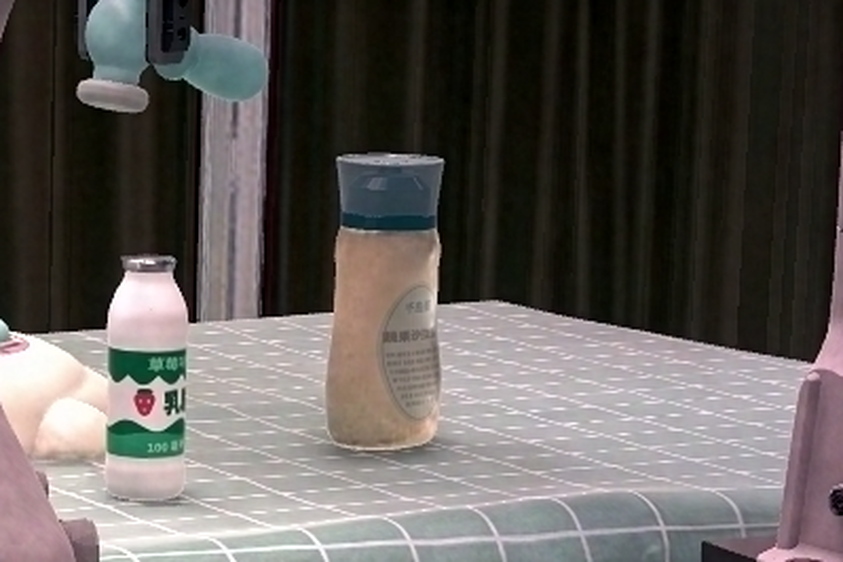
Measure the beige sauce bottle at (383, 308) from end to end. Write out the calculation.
Real size ≈ 11.0 cm
Endpoints: (383, 230), (383, 450)
Size in pixels = 450 − 230 = 220 px
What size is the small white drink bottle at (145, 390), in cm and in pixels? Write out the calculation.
Real size ≈ 11.4 cm
Endpoints: (144, 500), (148, 255)
Size in pixels = √((148 − 144)² + (500 − 255)²) = 245 px
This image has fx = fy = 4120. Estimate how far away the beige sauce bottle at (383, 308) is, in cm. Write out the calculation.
Depth = focal length × real size / size in pixels = 4120 × 11.0 / 220 = 206.0 cm
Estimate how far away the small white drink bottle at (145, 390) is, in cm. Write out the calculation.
Depth = focal length × real size / size in pixels = 4120 × 11.4 / 245 = 191.7 cm
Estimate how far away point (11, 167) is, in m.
2.710
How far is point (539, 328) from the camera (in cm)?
251.4
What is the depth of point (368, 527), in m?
1.867
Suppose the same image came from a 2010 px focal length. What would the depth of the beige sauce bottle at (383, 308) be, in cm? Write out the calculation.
Depth = focal length × real size / size in pixels = 2010 × 11.0 / 220 = 100.5 cm
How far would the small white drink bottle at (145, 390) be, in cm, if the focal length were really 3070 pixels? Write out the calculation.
Depth = focal length × real size / size in pixels = 3070 × 11.4 / 245 = 142.8 cm
